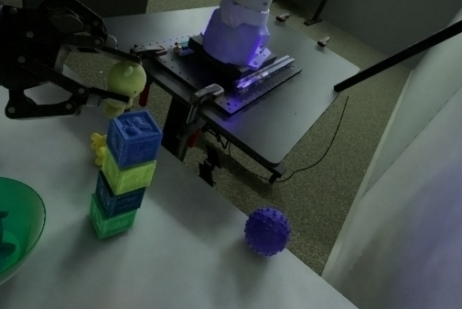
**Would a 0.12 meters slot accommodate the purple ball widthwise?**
Yes

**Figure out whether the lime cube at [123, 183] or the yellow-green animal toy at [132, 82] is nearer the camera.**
The yellow-green animal toy

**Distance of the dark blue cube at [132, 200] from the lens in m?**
Approximately 0.482 meters

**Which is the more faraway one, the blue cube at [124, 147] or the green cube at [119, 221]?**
The green cube

